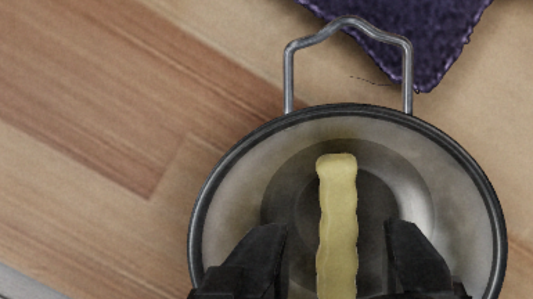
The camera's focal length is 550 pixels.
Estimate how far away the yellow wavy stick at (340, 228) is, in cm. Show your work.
Actual span ≈ 1.3 cm
Edges: (319, 228), (358, 228)
Span in pixels = 358 - 319 = 39 px
Distance = focal length · actual span / span in pixels = 550 · 1.3 / 39 = 18.3 cm
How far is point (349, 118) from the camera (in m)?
0.170
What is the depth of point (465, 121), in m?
0.187
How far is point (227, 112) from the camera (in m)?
0.186
